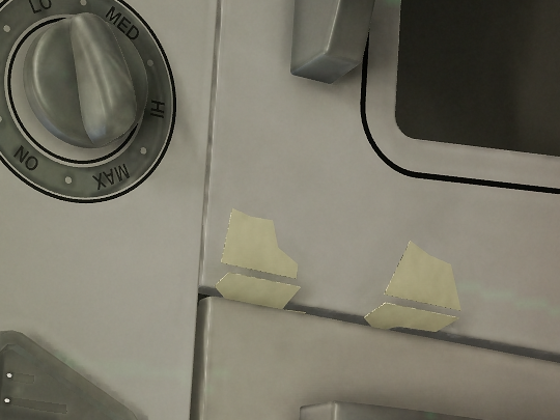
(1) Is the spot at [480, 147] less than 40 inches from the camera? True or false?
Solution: true
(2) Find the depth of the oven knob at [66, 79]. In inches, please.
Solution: 23.4 inches
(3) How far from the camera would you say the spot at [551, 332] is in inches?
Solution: 26.3 inches
